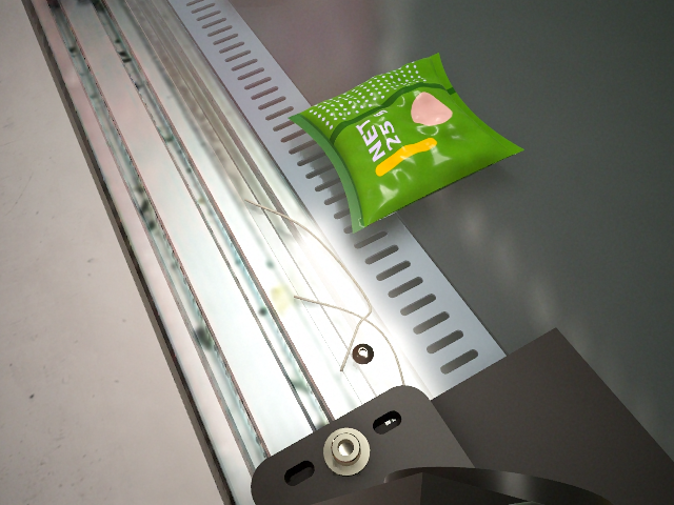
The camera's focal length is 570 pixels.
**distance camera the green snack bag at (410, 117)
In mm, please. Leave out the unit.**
295

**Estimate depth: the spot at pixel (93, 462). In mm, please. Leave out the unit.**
232

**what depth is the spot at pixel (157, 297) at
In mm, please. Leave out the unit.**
279

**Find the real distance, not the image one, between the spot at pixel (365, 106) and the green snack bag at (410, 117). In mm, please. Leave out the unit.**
25

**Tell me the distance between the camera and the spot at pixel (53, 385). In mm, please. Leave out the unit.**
252

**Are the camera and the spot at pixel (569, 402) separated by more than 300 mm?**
Nope.

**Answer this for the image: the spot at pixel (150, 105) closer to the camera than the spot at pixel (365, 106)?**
Nope.

